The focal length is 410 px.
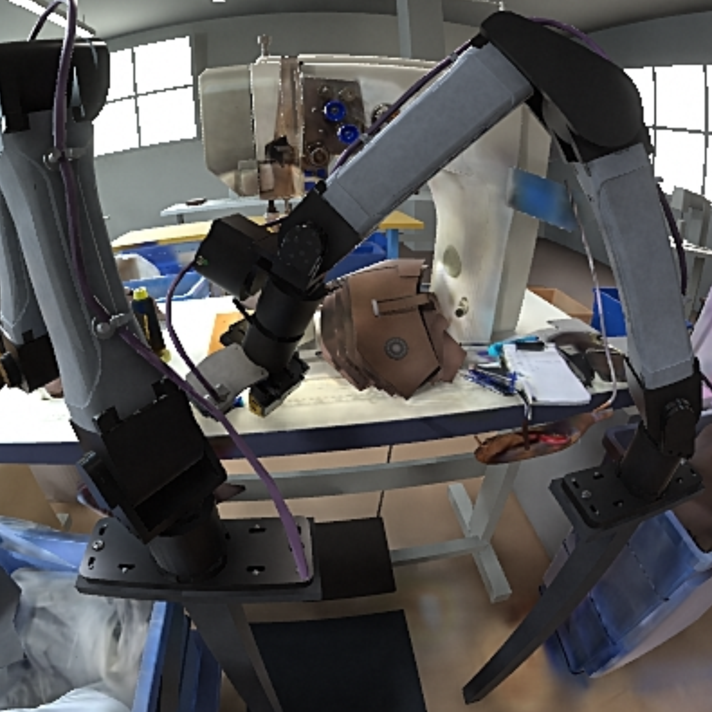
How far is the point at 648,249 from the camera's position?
253 millimetres

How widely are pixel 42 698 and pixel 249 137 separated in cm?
82.3

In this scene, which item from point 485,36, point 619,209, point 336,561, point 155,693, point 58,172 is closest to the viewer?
point 58,172

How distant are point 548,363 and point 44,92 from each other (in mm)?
673

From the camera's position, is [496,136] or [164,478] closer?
[164,478]

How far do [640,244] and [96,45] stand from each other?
0.40m

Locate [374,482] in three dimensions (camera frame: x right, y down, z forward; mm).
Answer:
(51, 319, 1003)

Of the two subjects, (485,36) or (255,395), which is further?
(255,395)

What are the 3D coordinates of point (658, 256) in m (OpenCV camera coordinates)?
(0.239, -0.077, 0.252)

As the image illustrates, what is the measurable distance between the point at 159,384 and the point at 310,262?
151mm

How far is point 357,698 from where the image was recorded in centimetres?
70.9

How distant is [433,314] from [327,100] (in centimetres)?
36.5

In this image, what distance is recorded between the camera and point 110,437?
201mm

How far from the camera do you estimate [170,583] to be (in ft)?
0.84

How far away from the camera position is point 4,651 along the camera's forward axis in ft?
1.05

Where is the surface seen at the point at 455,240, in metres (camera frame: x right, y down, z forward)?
(0.154, -0.174, 0.593)

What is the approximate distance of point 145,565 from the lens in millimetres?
267

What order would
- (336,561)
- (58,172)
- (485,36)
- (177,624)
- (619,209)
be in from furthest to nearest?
(336,561)
(177,624)
(619,209)
(485,36)
(58,172)

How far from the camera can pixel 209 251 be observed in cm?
35.9

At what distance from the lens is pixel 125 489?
8.33 inches

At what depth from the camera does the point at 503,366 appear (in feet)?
1.98

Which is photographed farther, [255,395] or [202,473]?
[255,395]

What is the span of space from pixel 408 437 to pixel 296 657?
72.0 cm
